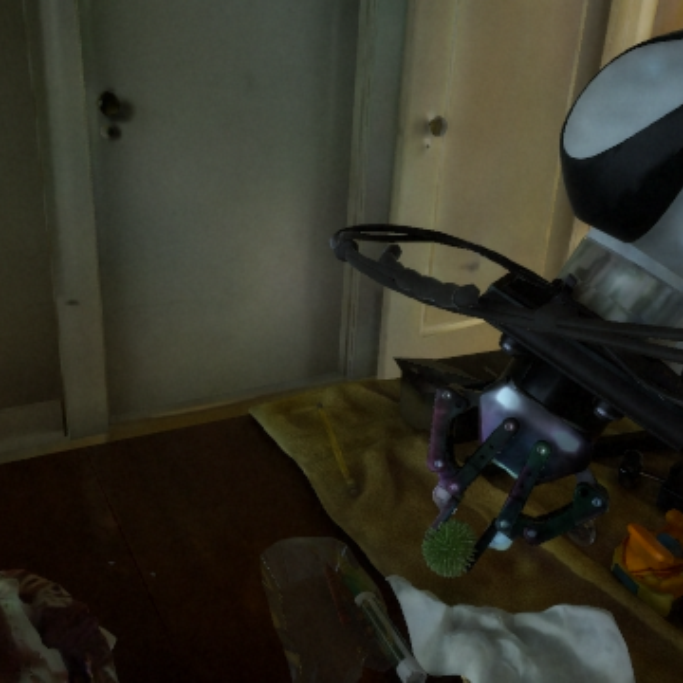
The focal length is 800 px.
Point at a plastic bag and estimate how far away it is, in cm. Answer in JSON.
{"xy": [317, 585], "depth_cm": 62.6}
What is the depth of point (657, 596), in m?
0.662
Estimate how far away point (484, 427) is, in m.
0.533
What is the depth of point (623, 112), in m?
0.356
